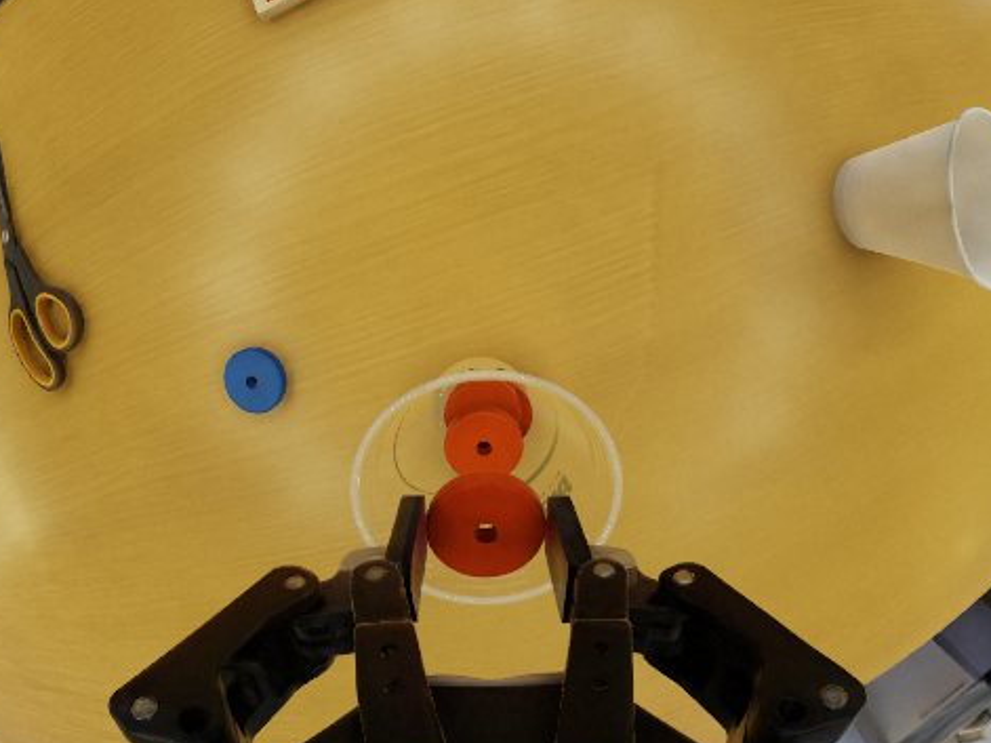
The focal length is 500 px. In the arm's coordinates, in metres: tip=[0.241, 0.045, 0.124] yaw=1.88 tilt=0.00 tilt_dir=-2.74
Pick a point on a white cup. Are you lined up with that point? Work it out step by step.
White cup: pixel (968, 213)
Spot straight below the gripper: (481, 430)
Gap right in the image: about 0.288 m
Gap up in the image: about 0.121 m
Image right, in the arm's axes = (cos(yaw), sin(yaw)) = (cos(1.88), sin(1.88)) = (-0.304, 0.953)
Image up, in the arm's axes = (-sin(yaw), cos(yaw)) = (-0.953, -0.304)
Move = gap right * image right + gap up * image up = 0.288 * (-0.304, 0.953) + 0.121 * (-0.953, -0.304) = (-0.203, 0.238) m
New position = tip + move = (0.241, 0.045) + (-0.203, 0.238) = (0.038, 0.283) m
Length of the move = sqrt((-0.203)^2 + 0.238^2) = 0.313 m
Lined up (within 0.02 m)? 0.313 >= 0.02, so no
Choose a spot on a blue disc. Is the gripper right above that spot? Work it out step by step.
Blue disc: pixel (240, 382)
Spot straight below the gripper: (481, 430)
Gap right in the image: about -0.135 m
Gap up in the image: about 0.012 m
Image right, in the arm's axes = (cos(yaw), sin(yaw)) = (cos(1.88), sin(1.88)) = (-0.304, 0.953)
Image up, in the arm's axes = (-sin(yaw), cos(yaw)) = (-0.953, -0.304)
Move = gap right * image right + gap up * image up = -0.135 * (-0.304, 0.953) + 0.012 * (-0.953, -0.304) = (0.030, -0.132) m
New position = tip + move = (0.241, 0.045) + (0.030, -0.132) = (0.271, -0.087) m
Length of the move = sqrt(0.030^2 + (-0.132)^2) = 0.135 m
Lined up (within 0.02 m)? 0.135 >= 0.02, so no
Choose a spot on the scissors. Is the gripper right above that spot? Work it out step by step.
Scissors: pixel (26, 291)
Spot straight below the gripper: (481, 430)
Gap right in the image: about -0.314 m
Gap up in the image: about 0.068 m
Image right, in the arm's axes = (cos(yaw), sin(yaw)) = (cos(1.88), sin(1.88)) = (-0.304, 0.953)
Image up, in the arm's axes = (-sin(yaw), cos(yaw)) = (-0.953, -0.304)
Move = gap right * image right + gap up * image up = -0.314 * (-0.304, 0.953) + 0.068 * (-0.953, -0.304) = (0.031, -0.320) m
New position = tip + move = (0.241, 0.045) + (0.031, -0.320) = (0.272, -0.275) m
Length of the move = sqrt(0.031^2 + (-0.320)^2) = 0.321 m
Lined up (within 0.02 m)? 0.321 >= 0.02, so no
